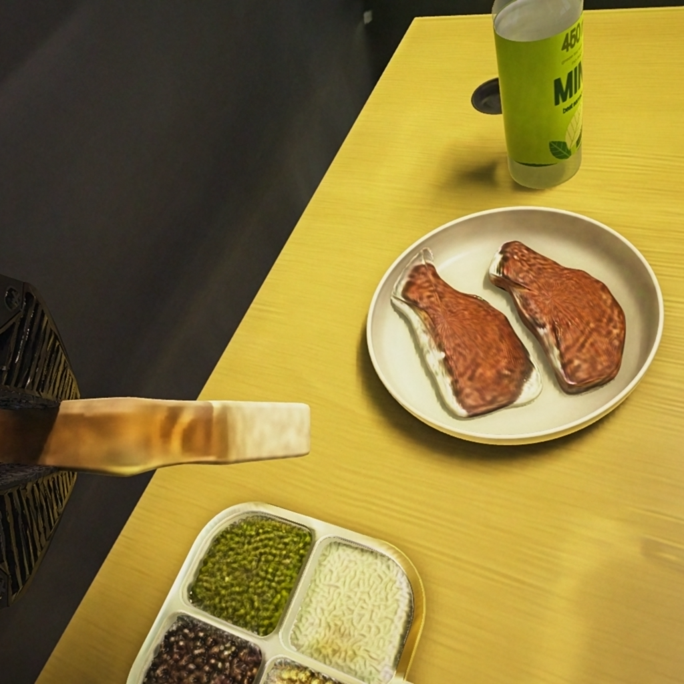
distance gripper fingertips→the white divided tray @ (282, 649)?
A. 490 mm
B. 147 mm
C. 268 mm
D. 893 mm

C. 268 mm

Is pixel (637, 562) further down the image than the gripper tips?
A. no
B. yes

B. yes

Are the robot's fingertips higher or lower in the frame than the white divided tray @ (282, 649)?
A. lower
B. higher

B. higher

